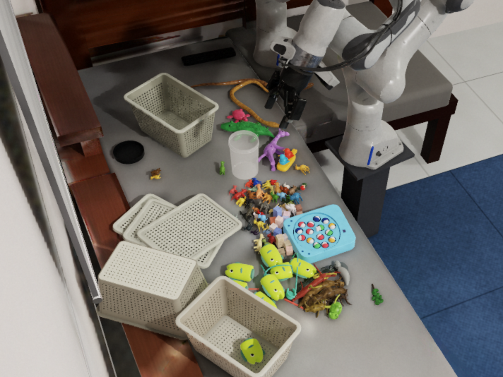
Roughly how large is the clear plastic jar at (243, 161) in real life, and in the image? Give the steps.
Actual size ≈ 15.8 cm
Edges: (243, 129), (243, 180)
Apparent size = 180 - 129 = 51 px
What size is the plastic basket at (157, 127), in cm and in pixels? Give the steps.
Actual size ≈ 28.6 cm
Edges: (135, 88), (211, 138)
Apparent size = √((211 - 135)² + (138 - 88)²) = 91 px
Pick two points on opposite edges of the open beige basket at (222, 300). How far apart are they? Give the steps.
Actual size ≈ 27.2 cm
Edges: (194, 299), (283, 361)
Apparent size = √((283 - 194)² + (361 - 299)²) = 108 px
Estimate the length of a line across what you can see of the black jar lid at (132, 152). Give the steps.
Actual size ≈ 10.5 cm
Edges: (113, 152), (144, 152)
Apparent size = 144 - 113 = 31 px
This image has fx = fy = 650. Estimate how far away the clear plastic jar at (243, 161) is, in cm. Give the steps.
Distance = focal length × actual size / apparent size = 650 × 15.8 / 51 = 201.4 cm
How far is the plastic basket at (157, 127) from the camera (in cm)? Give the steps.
Distance = focal length × actual size / apparent size = 650 × 28.6 / 91 = 204.3 cm
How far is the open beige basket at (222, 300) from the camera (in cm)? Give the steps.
Distance = focal length × actual size / apparent size = 650 × 27.2 / 108 = 163.7 cm
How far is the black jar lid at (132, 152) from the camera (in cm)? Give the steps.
Distance = focal length × actual size / apparent size = 650 × 10.5 / 31 = 220.2 cm
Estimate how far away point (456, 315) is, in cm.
233.3
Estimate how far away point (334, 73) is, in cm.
247.8
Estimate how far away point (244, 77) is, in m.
2.418
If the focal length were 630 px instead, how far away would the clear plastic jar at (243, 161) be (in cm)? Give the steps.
Distance = focal length × actual size / apparent size = 630 × 15.8 / 51 = 195.2 cm
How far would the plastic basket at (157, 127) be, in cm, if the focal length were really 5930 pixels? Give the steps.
Distance = focal length × actual size / apparent size = 5930 × 28.6 / 91 = 1863.7 cm
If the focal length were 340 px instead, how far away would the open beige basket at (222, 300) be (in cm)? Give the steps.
Distance = focal length × actual size / apparent size = 340 × 27.2 / 108 = 85.6 cm
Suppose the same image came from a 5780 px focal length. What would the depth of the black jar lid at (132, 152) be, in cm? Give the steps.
Distance = focal length × actual size / apparent size = 5780 × 10.5 / 31 = 1957.7 cm
